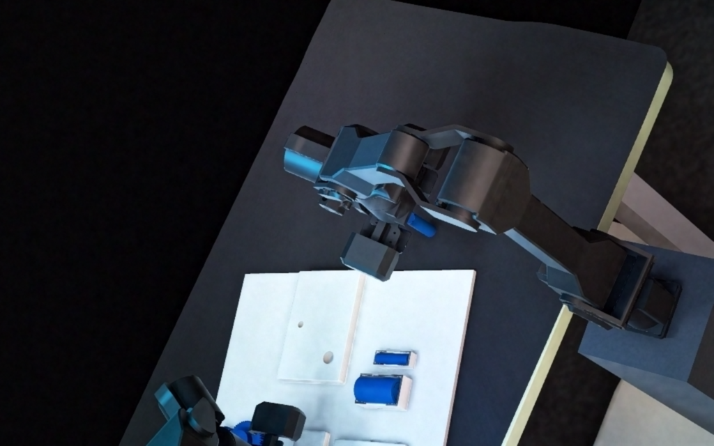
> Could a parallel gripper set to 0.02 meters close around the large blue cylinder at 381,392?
nope
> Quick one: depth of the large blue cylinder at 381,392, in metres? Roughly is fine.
around 1.6 meters
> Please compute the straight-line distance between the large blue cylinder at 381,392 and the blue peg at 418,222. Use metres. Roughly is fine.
around 0.2 meters
